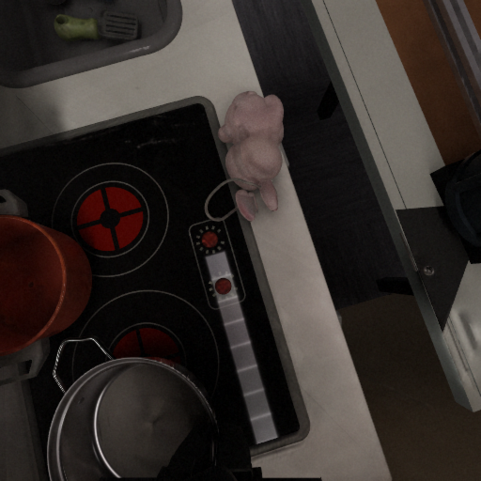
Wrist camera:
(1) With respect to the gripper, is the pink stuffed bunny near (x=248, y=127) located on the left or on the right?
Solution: Right
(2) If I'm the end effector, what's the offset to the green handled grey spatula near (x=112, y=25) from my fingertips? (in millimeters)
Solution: 120 mm left, 353 mm up, 88 mm forward
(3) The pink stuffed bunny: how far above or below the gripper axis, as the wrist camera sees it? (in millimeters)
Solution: 199 mm up
